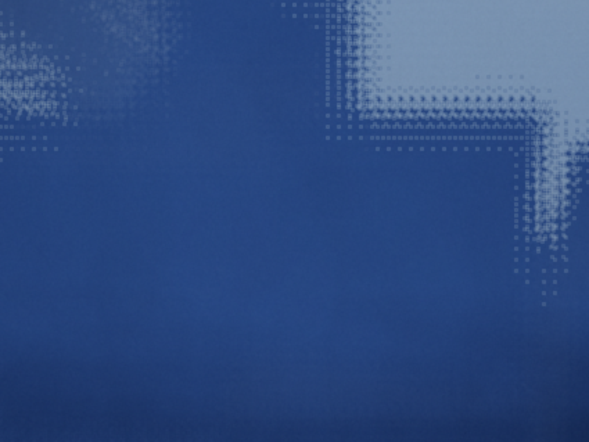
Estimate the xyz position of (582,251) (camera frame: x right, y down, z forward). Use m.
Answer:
(0.024, 0.003, 0.085)

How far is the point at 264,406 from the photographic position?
0.090 m

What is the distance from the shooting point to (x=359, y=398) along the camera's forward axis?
0.294ft

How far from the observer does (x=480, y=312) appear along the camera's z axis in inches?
3.42

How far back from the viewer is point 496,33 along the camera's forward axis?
0.254 ft

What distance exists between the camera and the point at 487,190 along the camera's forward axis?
8.3cm

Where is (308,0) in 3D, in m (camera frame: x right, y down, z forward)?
(0.001, -0.017, 0.076)

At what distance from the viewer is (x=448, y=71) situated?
79 millimetres

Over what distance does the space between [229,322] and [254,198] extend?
1.1 centimetres

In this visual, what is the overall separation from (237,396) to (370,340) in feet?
0.042

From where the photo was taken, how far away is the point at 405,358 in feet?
0.290

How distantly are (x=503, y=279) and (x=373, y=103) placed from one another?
1.9cm

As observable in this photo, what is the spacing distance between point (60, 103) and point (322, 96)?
0.020 metres

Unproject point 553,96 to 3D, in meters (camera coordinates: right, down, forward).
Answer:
(0.020, -0.010, 0.080)

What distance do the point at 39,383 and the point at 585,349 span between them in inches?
1.86

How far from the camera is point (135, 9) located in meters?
0.076

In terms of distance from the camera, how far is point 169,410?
0.293 ft
